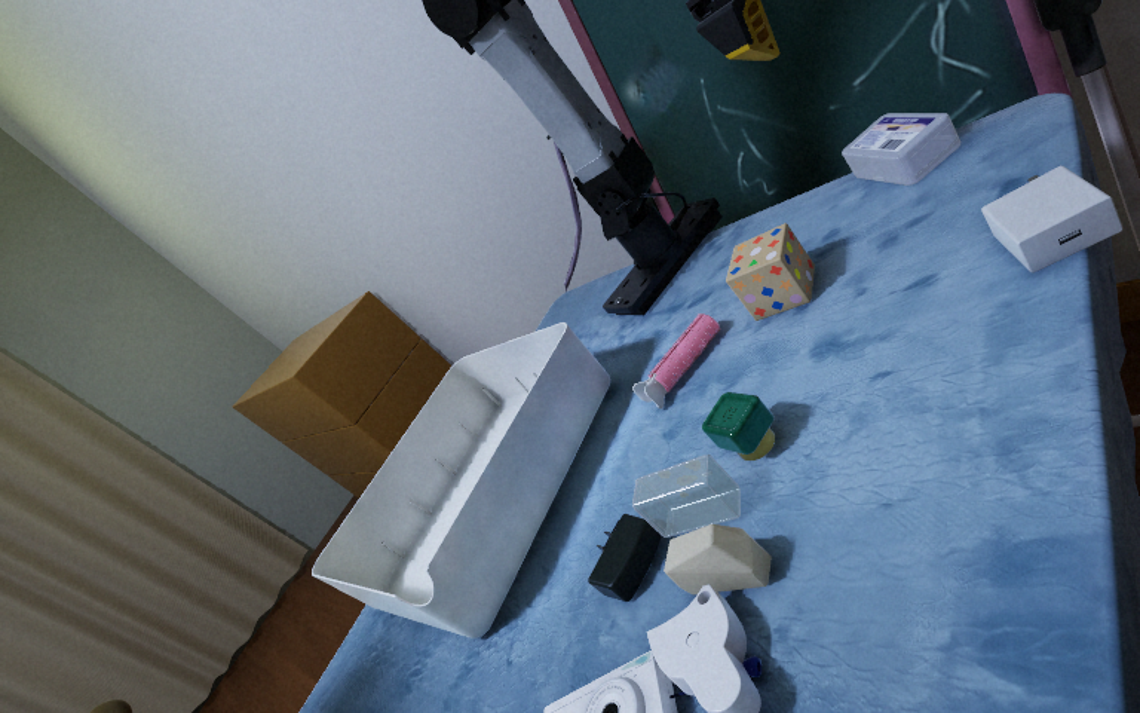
The distance between the lens and the labelled plastic case located at x=889, y=161 is five hundred fifty-five millimetres.
The white plastic tray is at a depth of seven hundred nineteen millimetres.
The breadth of the brown patterned cube located at x=777, y=268 is about eighty-one millimetres.
For the beige block versus the pink roller, closer to the camera is the beige block.
